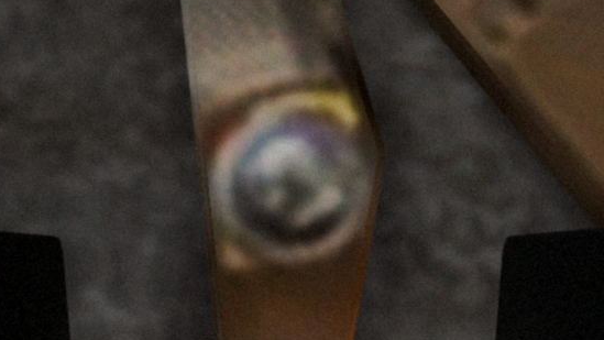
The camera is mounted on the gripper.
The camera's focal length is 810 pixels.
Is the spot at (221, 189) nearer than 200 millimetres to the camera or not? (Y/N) Y.
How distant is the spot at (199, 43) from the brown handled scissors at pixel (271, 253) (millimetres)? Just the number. 26
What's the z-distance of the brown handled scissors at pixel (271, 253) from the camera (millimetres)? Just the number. 91
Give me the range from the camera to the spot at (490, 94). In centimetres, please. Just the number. 10.1
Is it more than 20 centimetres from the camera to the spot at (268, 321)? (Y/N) N.
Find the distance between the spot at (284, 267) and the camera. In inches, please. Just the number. 3.6
